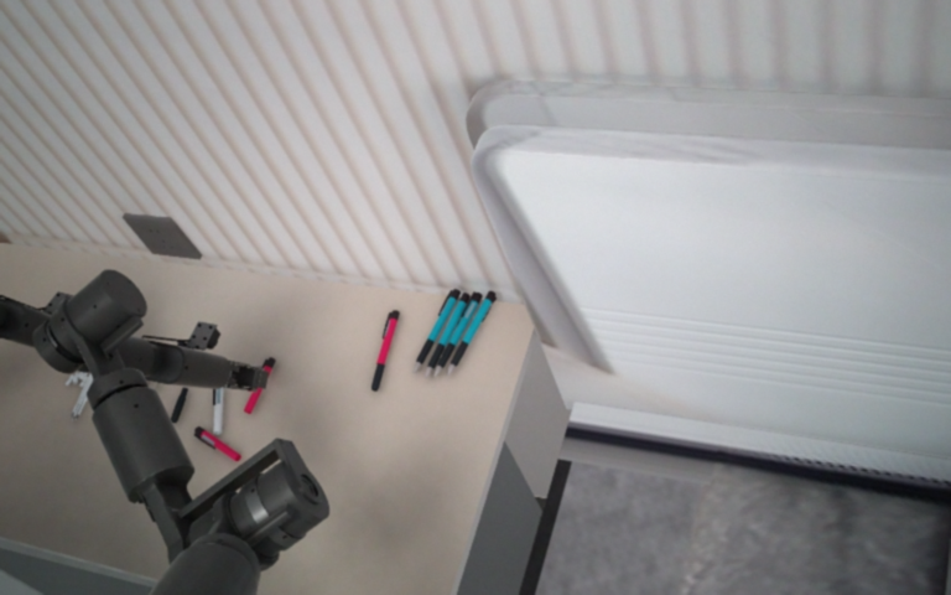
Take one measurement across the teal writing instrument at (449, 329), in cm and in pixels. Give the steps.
Real span ≈ 12.9 cm
Edge pixels: (426, 377), (468, 293)
Apparent span = √((468 − 426)² + (377 − 293)²) = 94 px
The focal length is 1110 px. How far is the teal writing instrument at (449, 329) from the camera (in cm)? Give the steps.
Distance from the camera = focal length × real span / apparent span = 1110 × 12.9 / 94 = 152.3 cm
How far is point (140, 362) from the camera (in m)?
1.195
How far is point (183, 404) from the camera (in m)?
1.497
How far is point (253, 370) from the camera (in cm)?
136.3
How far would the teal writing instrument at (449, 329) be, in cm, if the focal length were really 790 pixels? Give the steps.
Distance from the camera = focal length × real span / apparent span = 790 × 12.9 / 94 = 108.4 cm
